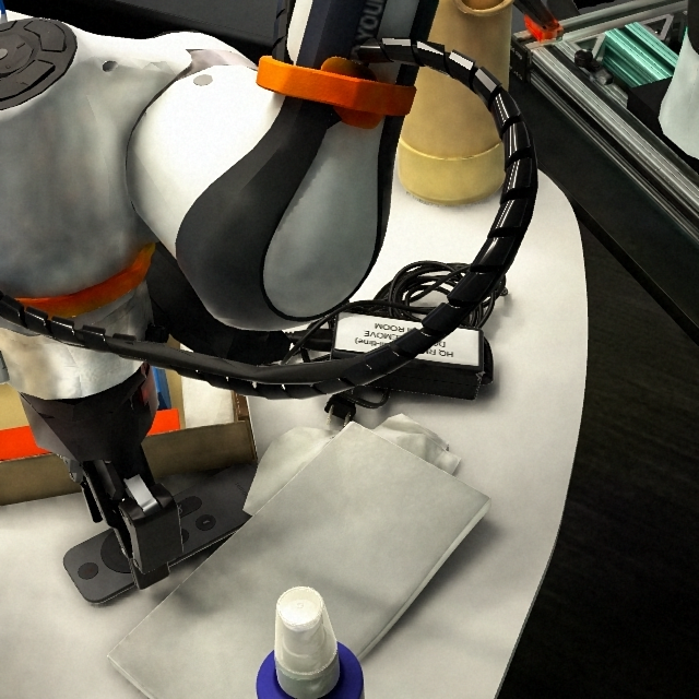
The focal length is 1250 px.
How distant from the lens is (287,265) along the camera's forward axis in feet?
1.81

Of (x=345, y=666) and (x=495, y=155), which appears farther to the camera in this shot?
(x=495, y=155)

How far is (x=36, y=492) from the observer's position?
2.769 ft

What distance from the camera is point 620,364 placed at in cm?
201.6

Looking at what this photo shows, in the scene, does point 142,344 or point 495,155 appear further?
point 495,155

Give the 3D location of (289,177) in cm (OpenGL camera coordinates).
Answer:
(-2.6, 7.4, -53.7)

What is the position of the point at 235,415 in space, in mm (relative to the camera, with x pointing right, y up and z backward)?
(-82, -47, -894)

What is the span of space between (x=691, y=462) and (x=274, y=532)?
119.7 centimetres

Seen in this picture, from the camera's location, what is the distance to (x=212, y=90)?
1.930 ft

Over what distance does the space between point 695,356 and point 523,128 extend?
5.295 ft

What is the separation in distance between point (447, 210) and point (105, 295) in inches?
19.63

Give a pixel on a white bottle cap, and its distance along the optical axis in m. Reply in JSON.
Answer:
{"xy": [297, 624], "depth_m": 0.536}

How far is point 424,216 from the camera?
1.06 meters

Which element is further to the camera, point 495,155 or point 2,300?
point 495,155

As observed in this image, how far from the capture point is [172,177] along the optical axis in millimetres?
573

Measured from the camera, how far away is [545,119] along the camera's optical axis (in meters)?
1.14

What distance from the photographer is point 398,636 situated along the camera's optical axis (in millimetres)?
758

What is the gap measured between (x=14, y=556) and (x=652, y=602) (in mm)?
1091
